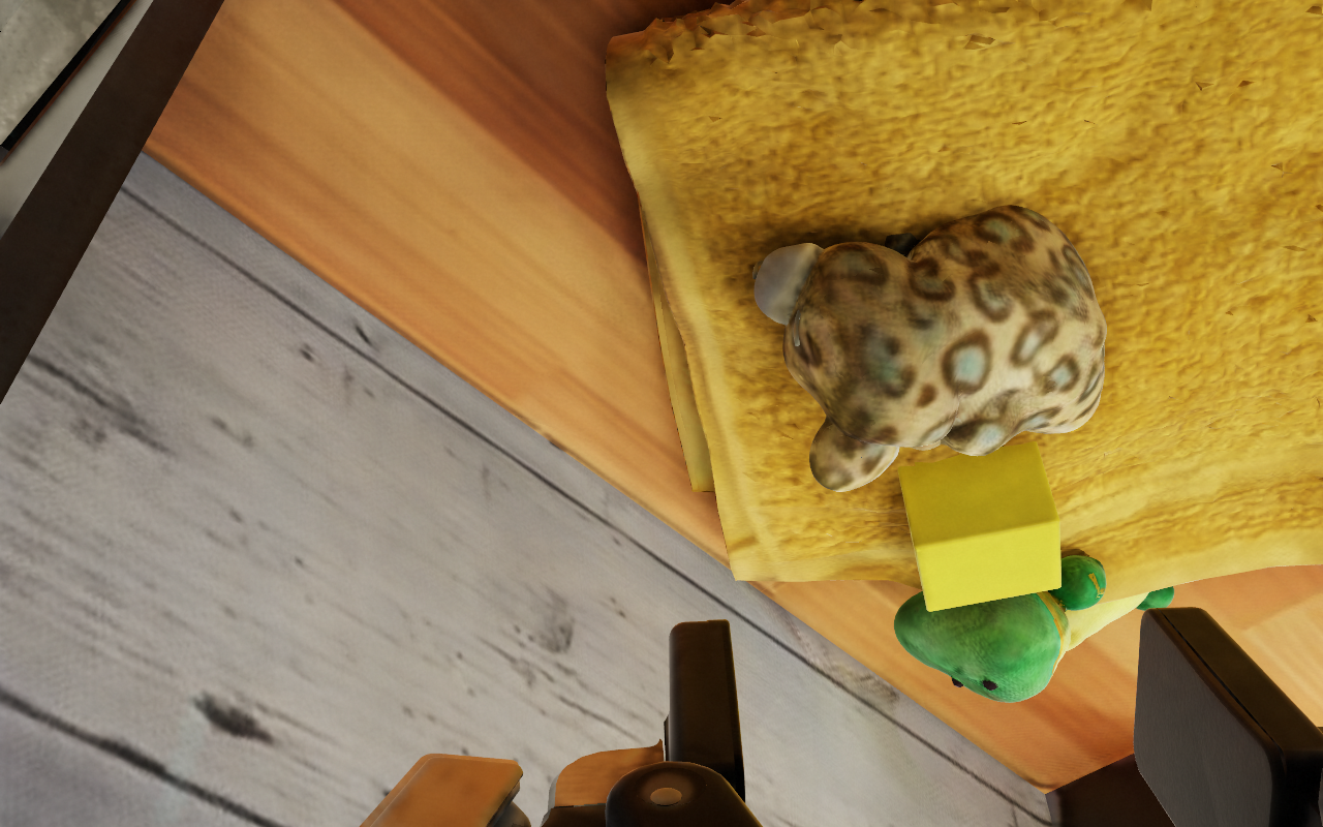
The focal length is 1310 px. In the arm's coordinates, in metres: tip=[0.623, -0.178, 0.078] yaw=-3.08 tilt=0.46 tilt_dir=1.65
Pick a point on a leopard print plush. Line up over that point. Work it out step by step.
Leopard print plush: pixel (905, 336)
Where the gripper would land: (837, 216)
Offset right in the picture ~ 0.010 m
Offset up in the picture ~ -0.007 m
Picture right, in the arm's axes = (cos(yaw), sin(yaw)) = (cos(-3.08), sin(-3.08)) = (-0.998, -0.062)
Picture up, in the arm's axes = (-sin(yaw), cos(yaw)) = (0.062, -0.998)
Move = offset right * picture right + offset up * picture up = 0.010 * (-0.998, -0.062) + (-0.007) * (0.062, -0.998) = (-0.010, 0.006) m
New position = tip + move = (0.623, -0.178) + (-0.010, 0.006) = (0.613, -0.172) m
Length of the move = sqrt((-0.010)**2 + 0.006**2) = 0.012 m
Lined up before the move (within 0.02 m)? 0.012 < 0.02, so yes
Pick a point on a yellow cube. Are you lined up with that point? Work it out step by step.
Yellow cube: pixel (949, 508)
Where the gripper would land: (837, 216)
Offset right in the picture ~ 0.024 m
Offset up in the picture ~ -0.060 m
Picture right, in the arm's axes = (cos(yaw), sin(yaw)) = (cos(-3.08), sin(-3.08)) = (-0.998, -0.062)
Picture up, in the arm's axes = (-sin(yaw), cos(yaw)) = (0.062, -0.998)
Move = offset right * picture right + offset up * picture up = 0.024 * (-0.998, -0.062) + (-0.060) * (0.062, -0.998) = (-0.028, 0.058) m
New position = tip + move = (0.623, -0.178) + (-0.028, 0.058) = (0.595, -0.120) m
Length of the move = sqrt((-0.028)**2 + 0.058**2) = 0.064 m
Lined up (within 0.02 m)? 0.064 >= 0.02, so no
